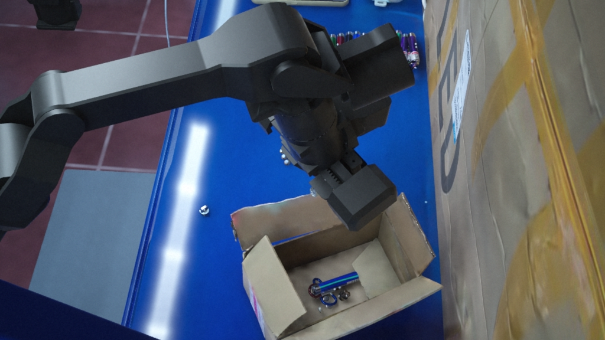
**Which of these two is further from the camera: the purple cylinder at 412,45, the blue laser pointer at 350,277?
(a) the purple cylinder
(b) the blue laser pointer**
(a)

**In terms of depth, which comes first from the camera: the spot at pixel 591,94 or the spot at pixel 61,32?
(a) the spot at pixel 61,32
(b) the spot at pixel 591,94**
(b)

**nearer the camera? the spot at pixel 427,166 or the spot at pixel 0,105
(a) the spot at pixel 0,105
(b) the spot at pixel 427,166**
(b)

**How far is the spot at pixel 61,32 located from the purple cylinder at 412,45?
(a) 171 cm
(b) 333 cm**
(a)

**Ranking the spot at pixel 277,218 and the spot at pixel 113,314 by distance from the camera, which comes out farther?
(a) the spot at pixel 113,314
(b) the spot at pixel 277,218**
(a)

